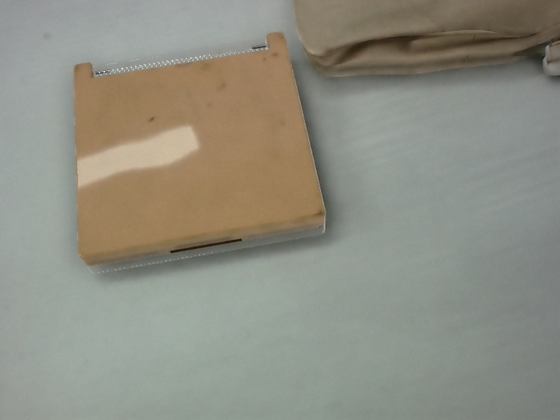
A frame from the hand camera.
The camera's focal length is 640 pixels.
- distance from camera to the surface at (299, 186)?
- 18 cm.
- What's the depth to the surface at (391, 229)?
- 18 cm.
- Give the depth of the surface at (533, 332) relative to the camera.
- 17 cm.
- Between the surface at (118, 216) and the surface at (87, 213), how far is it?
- 1 cm.
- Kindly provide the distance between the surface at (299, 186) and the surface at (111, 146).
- 6 cm.
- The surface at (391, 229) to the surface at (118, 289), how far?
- 8 cm.
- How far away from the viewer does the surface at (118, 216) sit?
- 18 cm.
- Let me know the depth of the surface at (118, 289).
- 18 cm.
